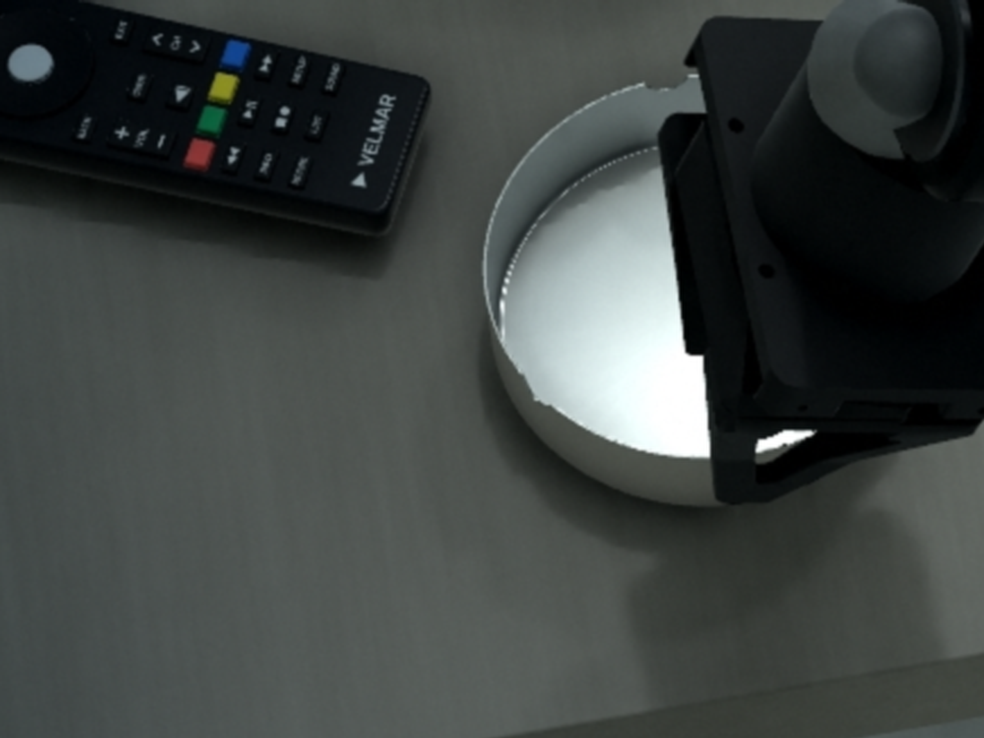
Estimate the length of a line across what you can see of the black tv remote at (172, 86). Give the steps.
Physical size ≈ 4.7 cm
Endpoints: (151, 190), (185, 24)
Apparent size = √((185 − 151)² + (190 − 24)²) = 169 px
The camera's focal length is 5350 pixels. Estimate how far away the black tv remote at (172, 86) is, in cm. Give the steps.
Distance = focal length × physical size / apparent size = 5350 × 4.7 / 169 = 148.8 cm
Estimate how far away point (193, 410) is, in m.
1.385
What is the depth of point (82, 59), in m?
1.415
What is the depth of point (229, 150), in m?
1.400
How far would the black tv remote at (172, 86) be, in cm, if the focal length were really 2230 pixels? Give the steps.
Distance = focal length × physical size / apparent size = 2230 × 4.7 / 169 = 62.0 cm
